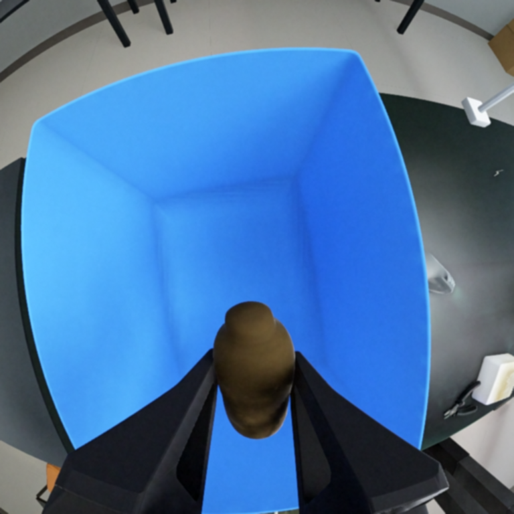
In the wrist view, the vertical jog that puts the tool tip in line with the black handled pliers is 26.0 centimetres down.
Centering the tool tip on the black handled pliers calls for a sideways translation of 34.4 centimetres right.
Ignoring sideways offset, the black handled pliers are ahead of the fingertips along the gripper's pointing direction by 6.6 centimetres.
